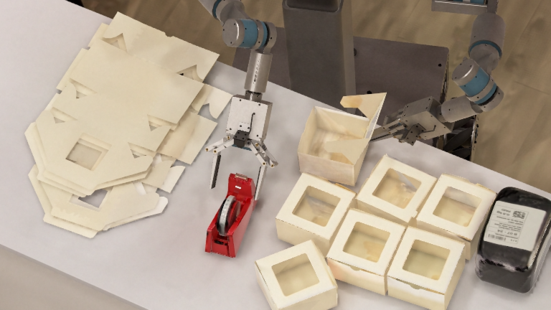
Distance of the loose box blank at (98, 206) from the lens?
The loose box blank at (98, 206) sits about 4.61 meters away.
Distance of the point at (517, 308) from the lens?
The point at (517, 308) sits about 4.42 meters away.
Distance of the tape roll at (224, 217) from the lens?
The tape roll at (224, 217) sits about 4.46 meters away.
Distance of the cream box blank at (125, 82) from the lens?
The cream box blank at (125, 82) sits about 4.77 meters away.
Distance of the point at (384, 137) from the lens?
The point at (384, 137) sits about 4.55 meters away.
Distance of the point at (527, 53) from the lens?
The point at (527, 53) sits about 5.83 meters away.
